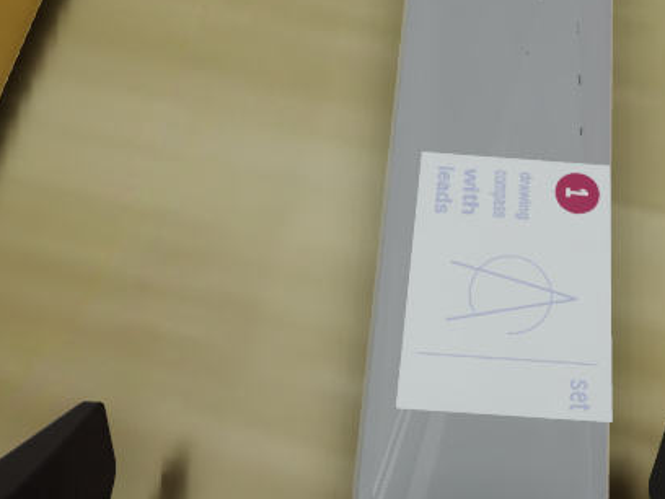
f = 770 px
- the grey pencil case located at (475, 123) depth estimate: 5.9 in
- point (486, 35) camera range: 6.1 in
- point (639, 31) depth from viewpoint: 6.8 in
